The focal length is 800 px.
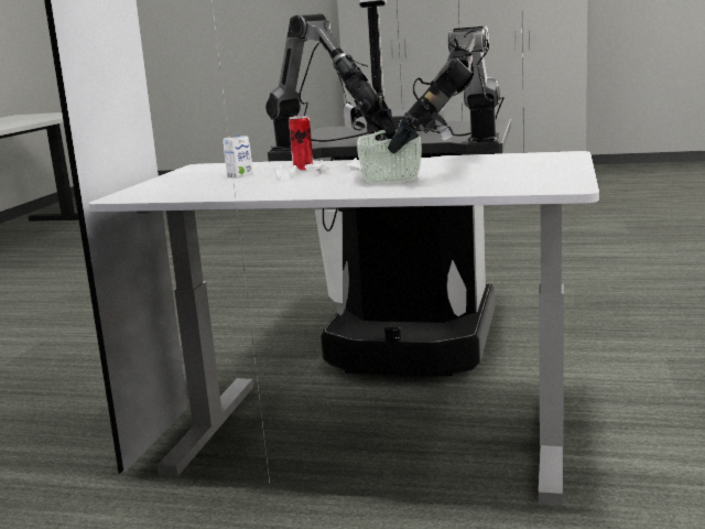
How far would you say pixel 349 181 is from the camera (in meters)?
1.989

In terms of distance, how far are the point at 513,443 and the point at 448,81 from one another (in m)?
0.998

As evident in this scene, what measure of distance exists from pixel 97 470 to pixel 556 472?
48.33 inches

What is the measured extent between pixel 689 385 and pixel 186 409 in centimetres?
156.1

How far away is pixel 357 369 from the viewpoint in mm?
2622

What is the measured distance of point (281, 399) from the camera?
255.4 cm

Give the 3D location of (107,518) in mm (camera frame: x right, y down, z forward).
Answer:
(-602, 624, 1965)

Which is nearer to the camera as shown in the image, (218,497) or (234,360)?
(218,497)

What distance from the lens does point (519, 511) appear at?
187.1 cm

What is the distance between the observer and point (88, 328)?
10.997 ft

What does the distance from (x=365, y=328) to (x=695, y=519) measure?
121.2 centimetres

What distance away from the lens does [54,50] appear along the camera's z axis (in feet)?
6.005

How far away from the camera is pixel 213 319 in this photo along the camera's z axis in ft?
11.034

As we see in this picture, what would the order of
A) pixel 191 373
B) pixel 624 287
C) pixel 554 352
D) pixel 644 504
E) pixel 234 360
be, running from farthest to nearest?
pixel 624 287 > pixel 234 360 > pixel 191 373 > pixel 554 352 > pixel 644 504

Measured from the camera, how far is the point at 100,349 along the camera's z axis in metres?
2.034

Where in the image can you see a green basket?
[371,173]

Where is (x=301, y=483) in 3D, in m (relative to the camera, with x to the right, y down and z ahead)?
(-0.132, 0.563, 2.060)

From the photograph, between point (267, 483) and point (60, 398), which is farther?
point (60, 398)
